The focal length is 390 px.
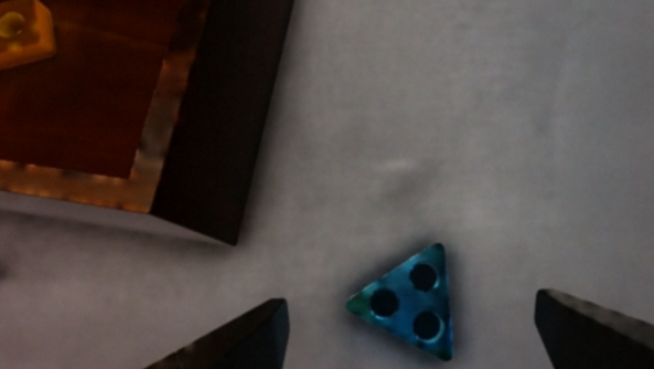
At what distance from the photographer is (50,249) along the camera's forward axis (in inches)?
7.57

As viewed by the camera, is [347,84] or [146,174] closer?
[146,174]

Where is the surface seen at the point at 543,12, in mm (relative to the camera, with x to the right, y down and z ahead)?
(110, -85, 192)

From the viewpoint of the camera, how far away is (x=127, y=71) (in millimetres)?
204

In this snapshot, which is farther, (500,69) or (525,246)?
(500,69)

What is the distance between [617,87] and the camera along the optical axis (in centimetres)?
17.5

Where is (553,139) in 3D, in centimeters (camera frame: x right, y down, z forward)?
(10.6, -2.1, 17.3)

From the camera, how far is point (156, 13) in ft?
0.692

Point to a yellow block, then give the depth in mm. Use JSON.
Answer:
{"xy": [4, 45], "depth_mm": 204}

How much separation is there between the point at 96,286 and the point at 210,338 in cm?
12.9

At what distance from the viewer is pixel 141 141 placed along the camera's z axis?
12.3cm

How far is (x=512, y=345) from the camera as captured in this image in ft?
0.491

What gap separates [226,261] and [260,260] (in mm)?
15

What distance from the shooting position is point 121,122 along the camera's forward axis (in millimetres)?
196

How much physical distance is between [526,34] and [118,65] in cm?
19.5

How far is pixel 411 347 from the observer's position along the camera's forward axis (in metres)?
0.156

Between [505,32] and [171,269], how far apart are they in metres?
0.192

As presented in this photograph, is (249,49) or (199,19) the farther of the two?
(249,49)
